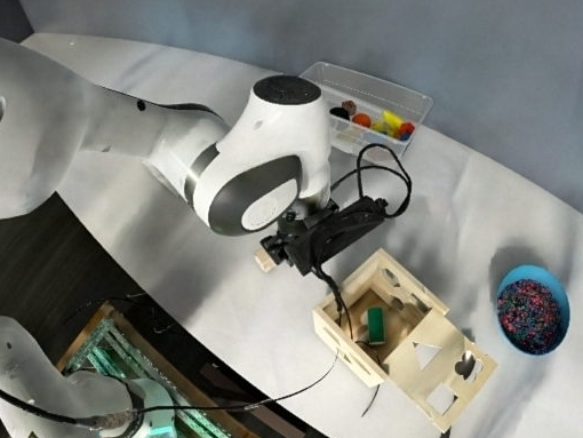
Question: Farther one, the blue bowl at (564, 302) or the point at (79, 316)?
Answer: The point at (79, 316)

Question: How far would I have to move to get from the wooden shape sorter cube at (422, 383) to the blue bowl at (564, 302) in a straight line? I need it in cm. Roughly is fine.
Answer: 36 cm

Question: What's the depth to the point at (34, 61)? I need it in cm. Roughly is fine.
Answer: 12 cm

Question: What's the distance between the point at (74, 333) and the point at (34, 61)? I need it in cm. Roughly is fine.
Answer: 212 cm

Question: Estimate the real-world distance between the point at (136, 86) and the point at (362, 309). I need it in cm. Roughly is fine.
Answer: 113 cm

Question: how about the point at (362, 309), is it farther than 100 cm from the camera
Answer: Nope

Question: Depth reading at the wooden shape sorter cube at (422, 383)? I need it in cm. Roughly is fine.
Answer: 36 cm

